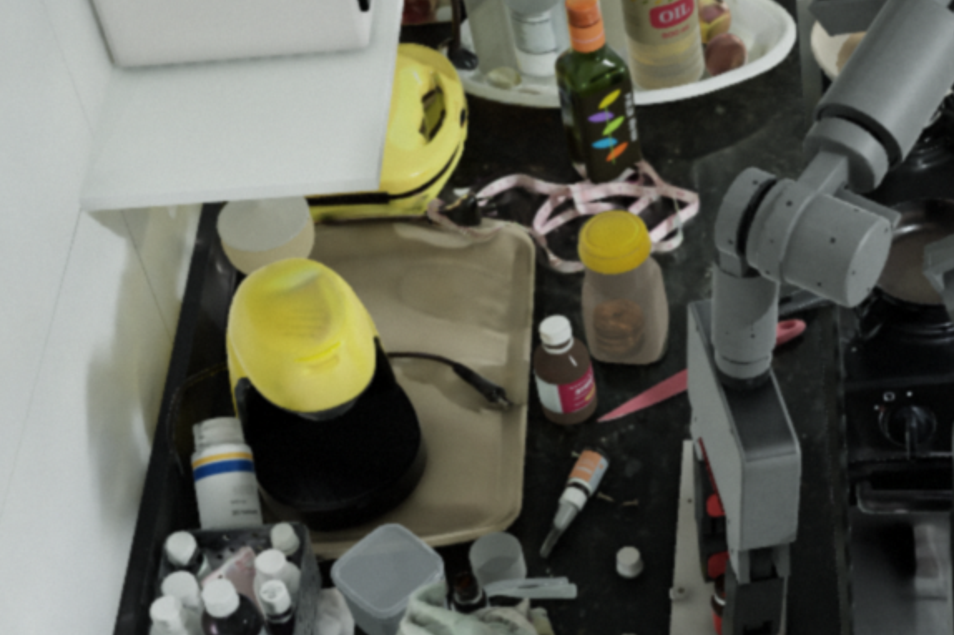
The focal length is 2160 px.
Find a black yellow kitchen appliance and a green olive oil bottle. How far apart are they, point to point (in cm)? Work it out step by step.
Black yellow kitchen appliance: at (306, 467), depth ≈ 204.4 cm
Green olive oil bottle: at (585, 95), depth ≈ 219.9 cm
Offset across the image ≈ 46.1 cm
Depth offset = 219.9 − 204.4 = 15.5 cm
Total distance = √(offset across the image² + depth offset²) = √(46.1² + 15.5²) = 48.6 cm
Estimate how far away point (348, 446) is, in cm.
205.5
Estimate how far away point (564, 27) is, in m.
2.390
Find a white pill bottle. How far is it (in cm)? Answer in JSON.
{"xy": [228, 494], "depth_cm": 199.8}
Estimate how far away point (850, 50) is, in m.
2.445
